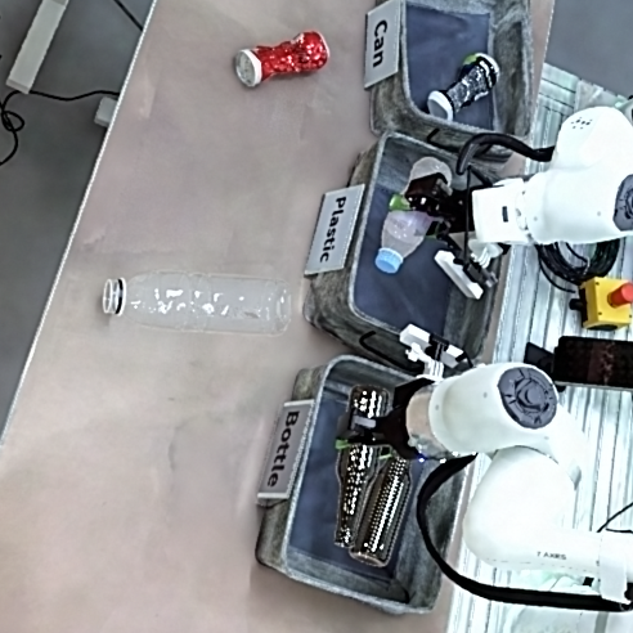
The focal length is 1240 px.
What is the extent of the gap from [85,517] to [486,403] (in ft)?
1.702

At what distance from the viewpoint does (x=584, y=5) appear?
3.159 meters

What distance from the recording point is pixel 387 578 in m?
1.637

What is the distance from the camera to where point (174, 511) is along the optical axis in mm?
1562

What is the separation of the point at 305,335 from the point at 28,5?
4.169ft

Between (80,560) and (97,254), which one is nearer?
(80,560)

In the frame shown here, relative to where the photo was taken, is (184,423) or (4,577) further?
(184,423)

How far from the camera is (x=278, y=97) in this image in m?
1.759

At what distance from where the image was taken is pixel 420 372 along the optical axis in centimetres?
169.8

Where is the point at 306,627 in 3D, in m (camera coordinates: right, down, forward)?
(-0.009, 0.379, 1.586)

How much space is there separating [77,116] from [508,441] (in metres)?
1.534

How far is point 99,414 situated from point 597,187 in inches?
25.92

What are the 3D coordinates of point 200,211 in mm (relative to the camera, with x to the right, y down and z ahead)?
(-154, -140, 1672)

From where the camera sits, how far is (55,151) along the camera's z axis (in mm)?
2537

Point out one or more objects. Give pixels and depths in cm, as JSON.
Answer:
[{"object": "bottle sign", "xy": [291, 420], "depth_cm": 159.8}, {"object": "red crushed can", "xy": [251, 62], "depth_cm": 171.0}, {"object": "clear plastic bottle", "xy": [254, 306], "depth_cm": 158.5}, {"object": "black crushed can", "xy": [483, 75], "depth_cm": 182.9}, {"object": "plastic sign", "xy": [337, 221], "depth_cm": 168.9}]

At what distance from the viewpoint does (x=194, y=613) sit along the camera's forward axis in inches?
60.69

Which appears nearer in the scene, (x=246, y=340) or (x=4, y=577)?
(x=4, y=577)

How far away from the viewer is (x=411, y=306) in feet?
5.738
